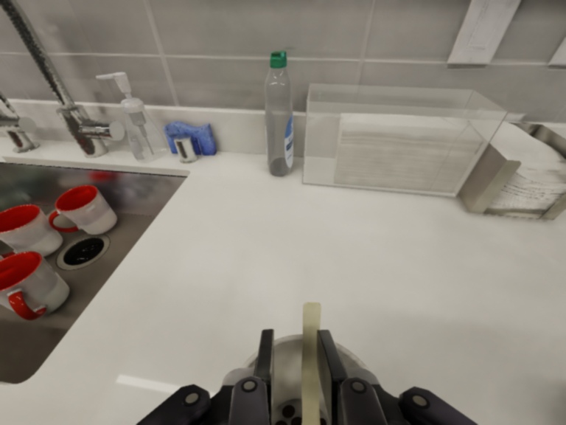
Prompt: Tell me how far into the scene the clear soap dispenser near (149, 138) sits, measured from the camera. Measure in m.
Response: roughly 0.537 metres

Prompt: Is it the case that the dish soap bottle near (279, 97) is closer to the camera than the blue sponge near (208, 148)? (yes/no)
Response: yes

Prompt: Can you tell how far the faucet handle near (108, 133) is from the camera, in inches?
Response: roughly 20.8 inches

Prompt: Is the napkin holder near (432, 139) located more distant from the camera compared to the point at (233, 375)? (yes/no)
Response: yes

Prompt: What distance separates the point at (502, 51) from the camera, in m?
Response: roughly 0.406 metres

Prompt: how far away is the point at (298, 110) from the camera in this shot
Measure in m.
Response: roughly 0.521 metres

